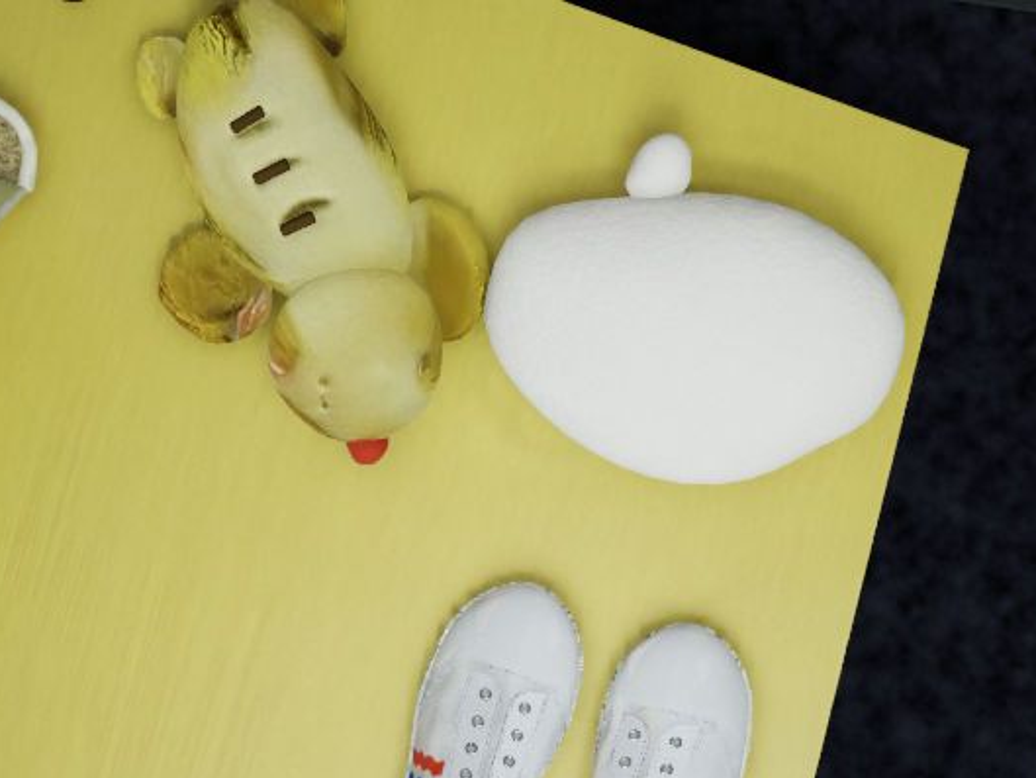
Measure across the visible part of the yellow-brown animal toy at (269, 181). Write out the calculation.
Actual size ≈ 26.9 cm
Edge pixels: (186, 41), (412, 422)
Apparent size = √((412 - 186)² + (422 - 41)²) = 443 px
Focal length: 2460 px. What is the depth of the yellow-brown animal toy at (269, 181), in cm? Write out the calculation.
Depth = focal length · actual size / apparent size = 2460 · 26.9 / 443 = 149.4 cm
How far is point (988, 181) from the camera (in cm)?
229.5
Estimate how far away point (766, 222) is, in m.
1.457
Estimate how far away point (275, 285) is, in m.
1.481
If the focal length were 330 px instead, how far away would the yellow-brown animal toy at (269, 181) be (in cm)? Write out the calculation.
Depth = focal length · actual size / apparent size = 330 · 26.9 / 443 = 20.0 cm
